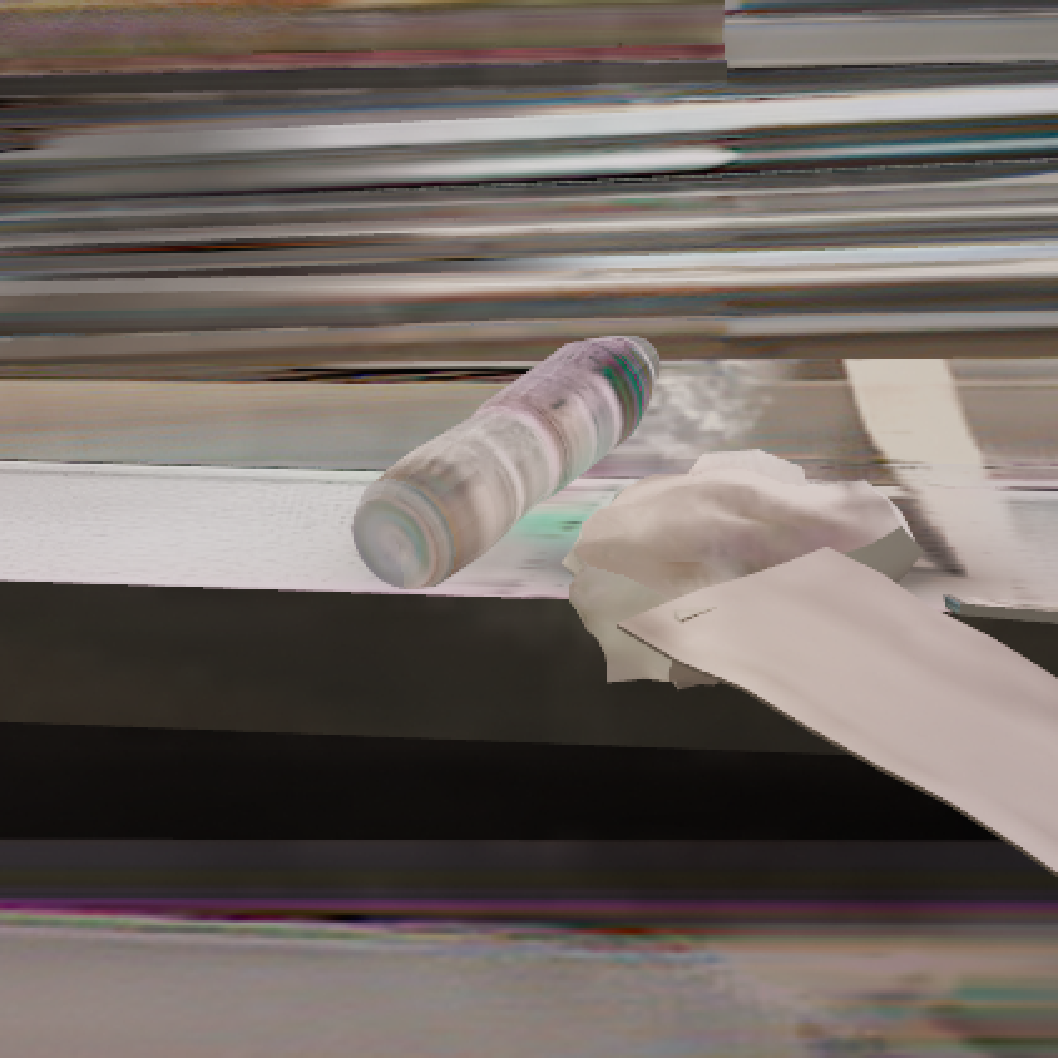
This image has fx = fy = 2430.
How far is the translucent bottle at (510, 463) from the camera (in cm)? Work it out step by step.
Real size: about 3.6 cm
Endpoints: (476, 414), (538, 503)
Size in pixels = sqrt((538 - 476)^2 + (503 - 414)^2) = 108 px
Depth = focal length * real size / size in pixels = 2430 * 3.6 / 108 = 81.0 cm
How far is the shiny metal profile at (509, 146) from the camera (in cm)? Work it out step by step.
Real size: about 6.1 cm
Endpoints: (508, 117), (511, 182)
Size in pixels = sqrt((511 - 508)^2 + (182 - 117)^2) = 65 px
Depth = focal length * real size / size in pixels = 2430 * 6.1 / 65 = 228.0 cm
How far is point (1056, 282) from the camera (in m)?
2.112
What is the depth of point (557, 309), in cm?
214.5
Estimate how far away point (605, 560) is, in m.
0.743
